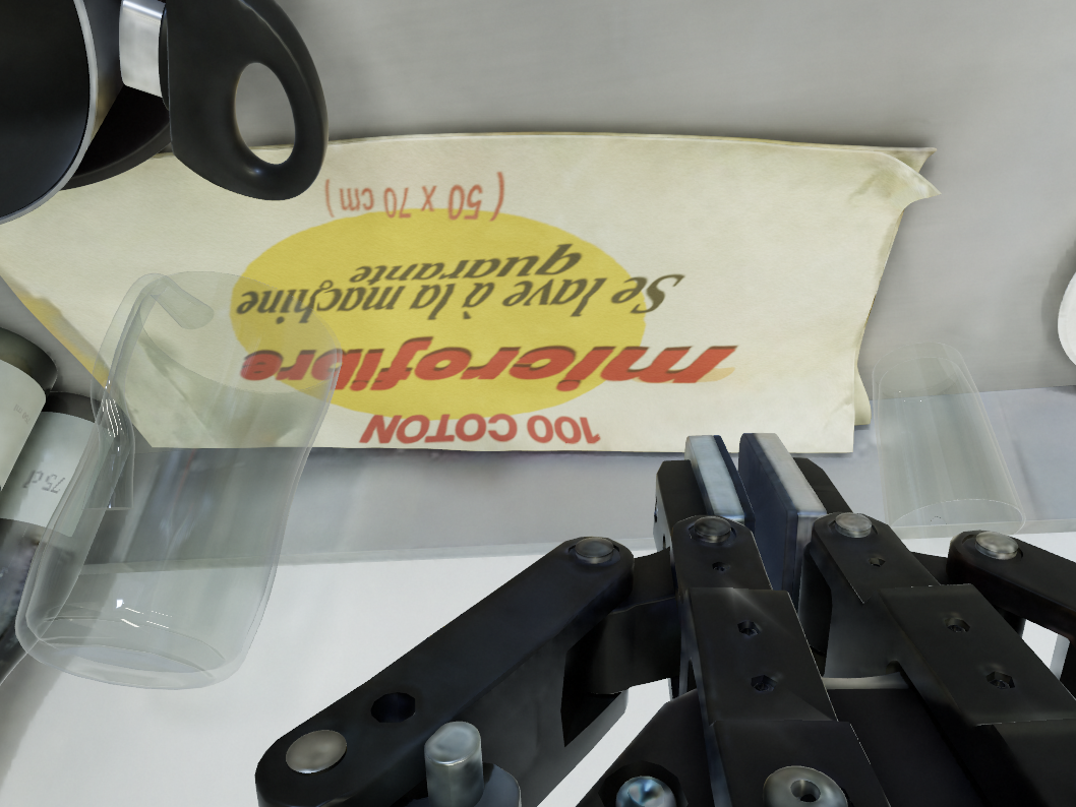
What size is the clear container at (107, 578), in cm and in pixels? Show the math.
True span ≈ 23.2 cm
Edges: (117, 684), (246, 277)
Span in pixels = sqrt((246 - 117)^2 + (684 - 277)^2) = 427 px
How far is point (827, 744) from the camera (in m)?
0.072
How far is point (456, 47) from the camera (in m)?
0.364
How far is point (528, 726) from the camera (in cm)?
10.0
